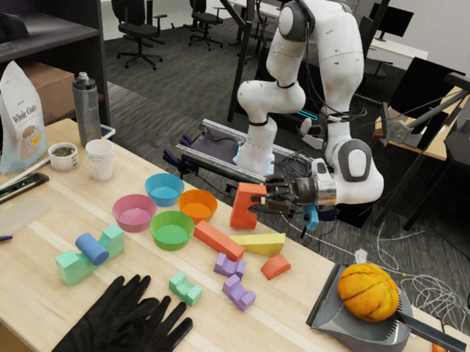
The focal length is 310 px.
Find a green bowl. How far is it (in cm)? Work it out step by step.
Position in the image: (168, 223)
Endpoints: (153, 238), (193, 221)
Apparent size = √((193 - 153)² + (238 - 221)²) = 43 px
True size ≈ 12.1 cm
Distance = focal length · true size / apparent size = 310 · 12.1 / 43 = 87.2 cm
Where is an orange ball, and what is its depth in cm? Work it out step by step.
Position in the image: (355, 285)
Endpoints: (346, 306), (390, 277)
Apparent size = √((390 - 346)² + (306 - 277)²) = 53 px
True size ≈ 12.8 cm
Distance = focal length · true size / apparent size = 310 · 12.8 / 53 = 74.9 cm
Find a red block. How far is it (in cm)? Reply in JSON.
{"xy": [240, 221], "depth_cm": 91.7}
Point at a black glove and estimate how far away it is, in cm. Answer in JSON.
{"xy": [137, 334], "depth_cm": 65.6}
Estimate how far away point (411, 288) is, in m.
2.108
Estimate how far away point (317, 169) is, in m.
0.835
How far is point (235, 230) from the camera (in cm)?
93.9
